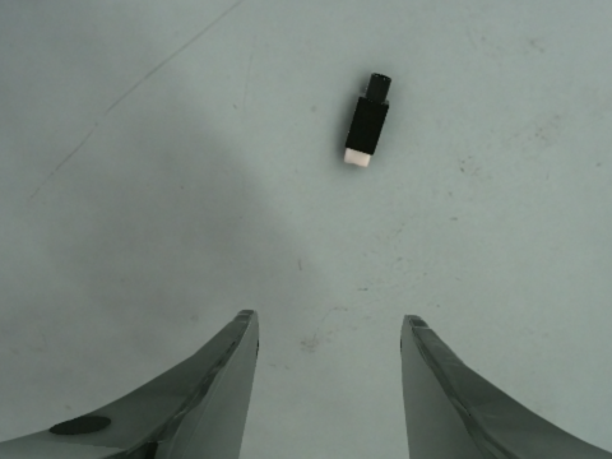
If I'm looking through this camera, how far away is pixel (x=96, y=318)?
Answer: approx. 296 mm
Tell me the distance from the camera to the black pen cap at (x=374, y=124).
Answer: approx. 201 mm
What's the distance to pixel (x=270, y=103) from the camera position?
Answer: approx. 218 mm
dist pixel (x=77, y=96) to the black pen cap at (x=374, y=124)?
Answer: approx. 144 mm
